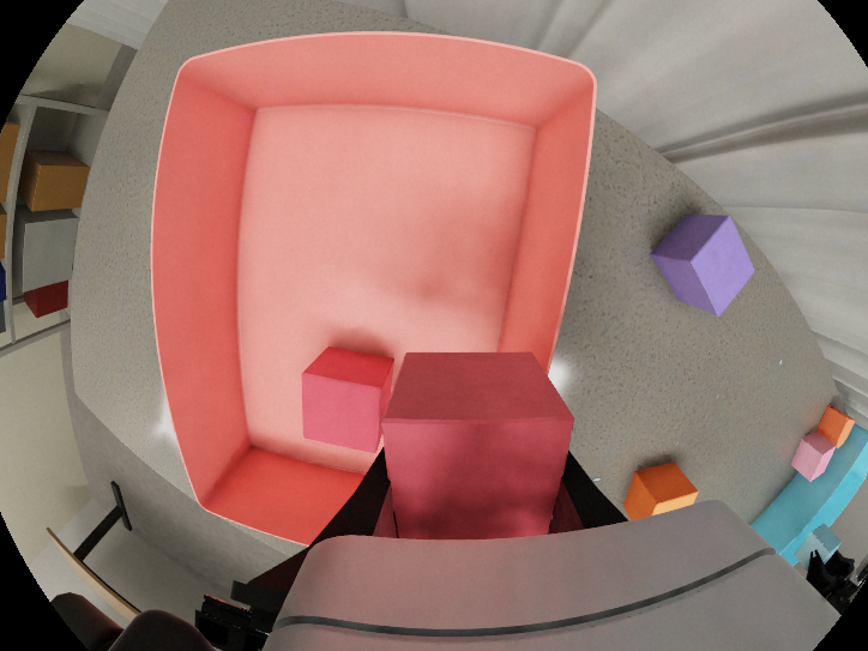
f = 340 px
Input: Measured only along the gripper's pointing direction, how far away from the fingertips is the purple block at (707, 247) in inches?
Output: 4.2
Input: Where's the purple block at (707, 247) relative to the claw, left or right?
Output: right
